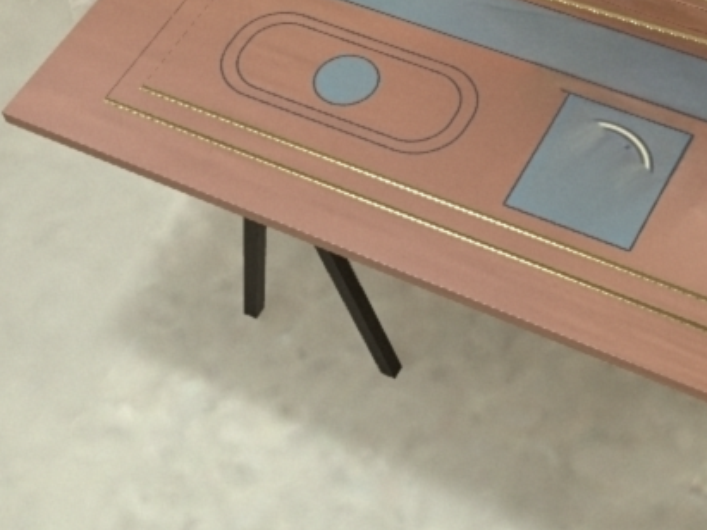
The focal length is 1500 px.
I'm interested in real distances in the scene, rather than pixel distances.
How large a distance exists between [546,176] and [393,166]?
0.270m

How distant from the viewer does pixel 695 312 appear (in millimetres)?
2380

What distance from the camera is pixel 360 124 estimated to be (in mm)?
2692

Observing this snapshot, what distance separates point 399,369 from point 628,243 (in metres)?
1.073

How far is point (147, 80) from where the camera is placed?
2819 mm

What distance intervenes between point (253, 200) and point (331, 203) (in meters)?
0.137

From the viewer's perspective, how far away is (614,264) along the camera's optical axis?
8.041ft

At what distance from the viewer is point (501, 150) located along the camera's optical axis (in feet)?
8.590

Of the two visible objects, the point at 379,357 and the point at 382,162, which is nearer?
the point at 382,162

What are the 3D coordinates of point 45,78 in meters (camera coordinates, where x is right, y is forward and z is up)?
(-0.575, 2.853, 0.350)

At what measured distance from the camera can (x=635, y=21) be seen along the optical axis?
9.015 ft

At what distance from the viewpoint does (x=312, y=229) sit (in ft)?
8.443

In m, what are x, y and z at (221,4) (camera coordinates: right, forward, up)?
(-0.254, 2.907, 0.502)

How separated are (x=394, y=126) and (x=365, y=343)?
0.810 m

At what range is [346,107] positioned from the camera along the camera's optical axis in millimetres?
2720

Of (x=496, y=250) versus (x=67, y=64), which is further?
(x=67, y=64)

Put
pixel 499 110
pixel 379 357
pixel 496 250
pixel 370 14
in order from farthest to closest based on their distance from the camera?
pixel 379 357 → pixel 370 14 → pixel 499 110 → pixel 496 250

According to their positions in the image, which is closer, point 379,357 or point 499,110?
point 499,110

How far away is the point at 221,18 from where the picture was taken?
2886 mm

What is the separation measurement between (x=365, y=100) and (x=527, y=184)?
0.356m

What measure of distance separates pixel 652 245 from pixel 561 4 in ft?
1.891

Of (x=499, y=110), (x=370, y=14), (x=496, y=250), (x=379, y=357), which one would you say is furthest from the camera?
(x=379, y=357)

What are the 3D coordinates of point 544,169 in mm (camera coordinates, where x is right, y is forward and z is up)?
(331, 2583, 166)
